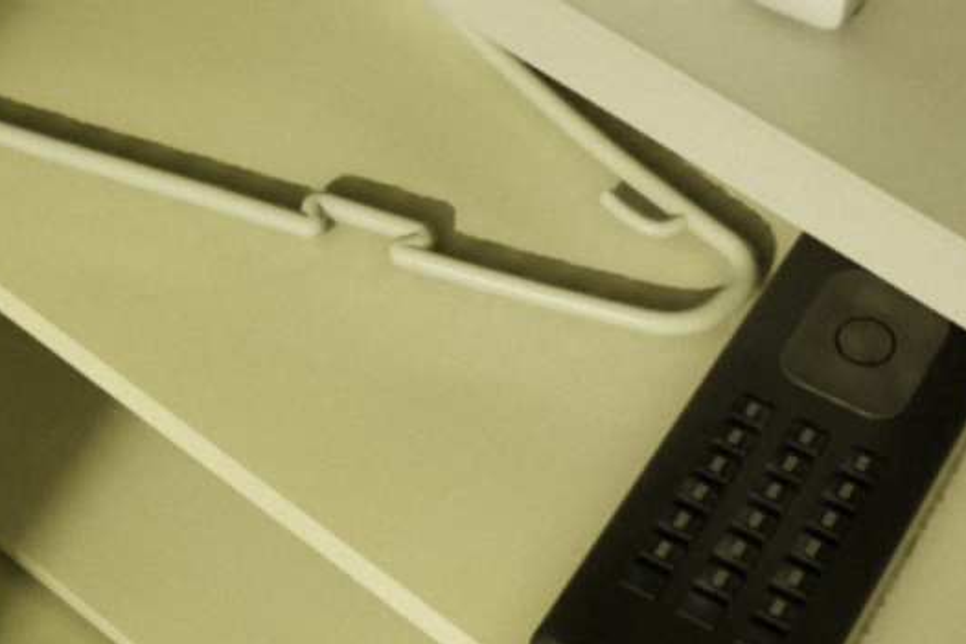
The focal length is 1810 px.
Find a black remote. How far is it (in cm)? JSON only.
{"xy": [764, 563], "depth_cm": 35.4}
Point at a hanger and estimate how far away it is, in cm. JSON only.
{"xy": [413, 253], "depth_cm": 41.8}
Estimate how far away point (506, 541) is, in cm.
38.3
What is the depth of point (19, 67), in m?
0.45
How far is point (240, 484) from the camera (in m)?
0.40
